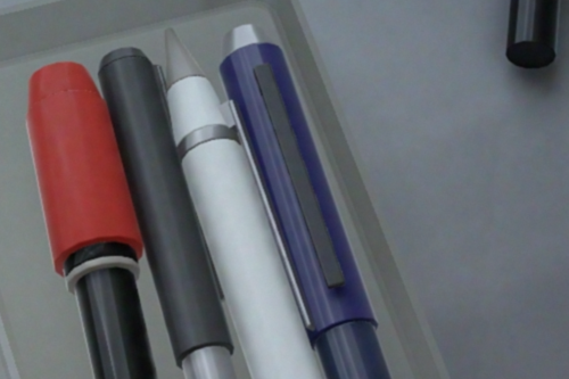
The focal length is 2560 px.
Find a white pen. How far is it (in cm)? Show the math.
Pixel: (199, 145)
Edges: (235, 328), (308, 304)
Size in pixels = √((308 − 235)² + (328 − 304)²) = 77 px
Real size ≈ 1.3 cm
Distance = focal length × real size ÷ size in pixels = 2560 × 1.3 ÷ 77 = 43.2 cm
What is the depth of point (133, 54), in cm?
45.7
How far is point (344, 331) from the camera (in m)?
0.430
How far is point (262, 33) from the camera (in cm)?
45.8
